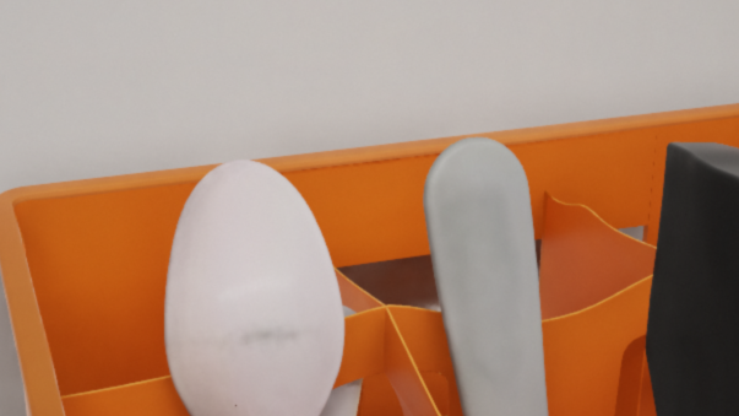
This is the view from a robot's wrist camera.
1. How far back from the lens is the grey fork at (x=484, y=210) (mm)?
Around 251 millimetres.
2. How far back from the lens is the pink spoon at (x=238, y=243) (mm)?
Around 239 millimetres.
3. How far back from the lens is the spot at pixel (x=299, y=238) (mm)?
Around 244 millimetres.
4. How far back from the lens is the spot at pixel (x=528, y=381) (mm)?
Around 259 millimetres.
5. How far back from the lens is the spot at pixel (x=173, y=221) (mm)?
Around 301 millimetres.
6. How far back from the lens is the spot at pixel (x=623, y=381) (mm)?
Around 305 millimetres.
